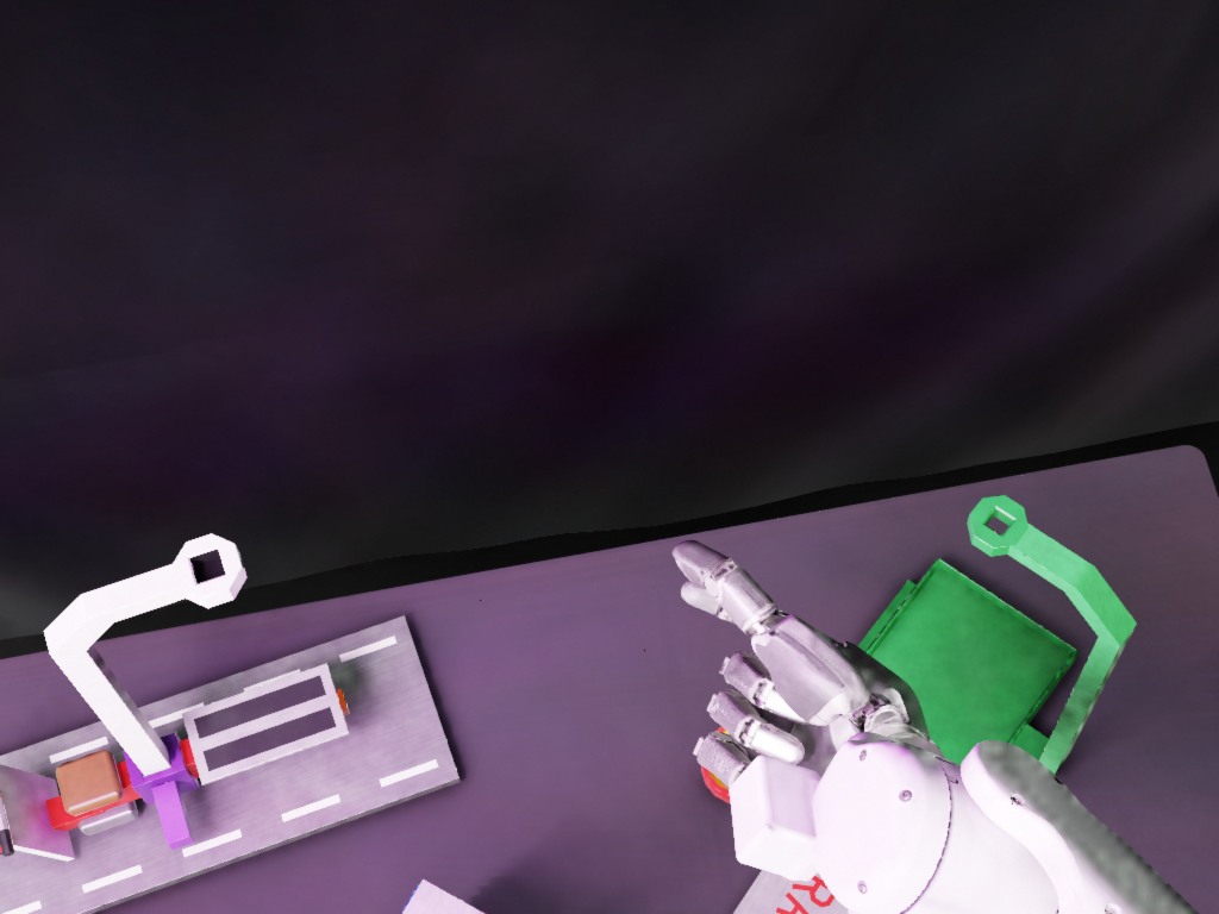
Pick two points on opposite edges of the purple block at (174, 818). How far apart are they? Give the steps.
True span ~ 3.8 cm
Edges: (164, 783), (182, 845)
Span in the image = sqrt((182 - 164)**2 + (845 - 783)**2) = 65 px
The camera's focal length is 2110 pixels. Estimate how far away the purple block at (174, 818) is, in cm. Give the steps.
Depth = focal length * true span / span in the image = 2110 * 3.8 / 65 = 123.4 cm
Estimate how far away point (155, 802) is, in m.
1.26
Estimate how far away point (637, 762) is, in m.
1.28
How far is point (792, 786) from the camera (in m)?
0.98
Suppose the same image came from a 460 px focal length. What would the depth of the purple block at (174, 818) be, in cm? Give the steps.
Depth = focal length * true span / span in the image = 460 * 3.8 / 65 = 26.9 cm
